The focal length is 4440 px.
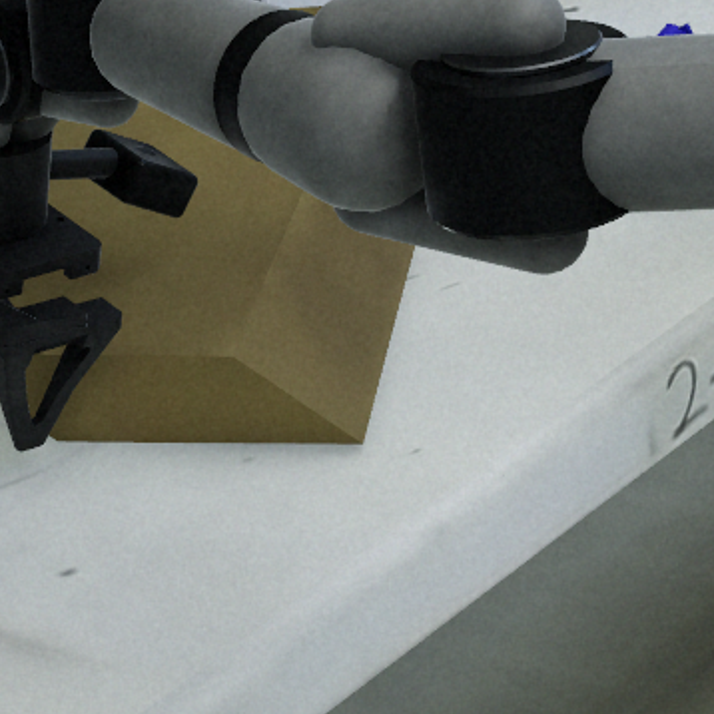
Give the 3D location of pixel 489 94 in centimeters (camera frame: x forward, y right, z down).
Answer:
(167.5, 5.0, -9.9)

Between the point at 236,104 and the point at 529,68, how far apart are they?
151mm

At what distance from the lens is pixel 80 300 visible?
6.972 feet

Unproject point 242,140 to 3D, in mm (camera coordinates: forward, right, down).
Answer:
(1790, -46, -87)

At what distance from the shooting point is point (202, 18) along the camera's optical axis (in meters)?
1.822

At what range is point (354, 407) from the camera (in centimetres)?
208.5

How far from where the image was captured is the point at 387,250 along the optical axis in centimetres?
221.4

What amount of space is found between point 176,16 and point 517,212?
218mm

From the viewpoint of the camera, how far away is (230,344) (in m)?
2.069

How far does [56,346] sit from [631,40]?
43.1cm

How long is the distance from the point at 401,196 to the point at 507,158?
74 millimetres

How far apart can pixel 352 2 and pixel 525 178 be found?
0.363 feet

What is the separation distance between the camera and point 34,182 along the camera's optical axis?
2.023 metres

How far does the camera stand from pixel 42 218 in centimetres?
204.2

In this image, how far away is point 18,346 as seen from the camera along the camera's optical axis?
78.95 inches

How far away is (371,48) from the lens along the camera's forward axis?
1.728 metres

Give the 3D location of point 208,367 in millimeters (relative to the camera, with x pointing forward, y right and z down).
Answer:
(2064, -69, 5)
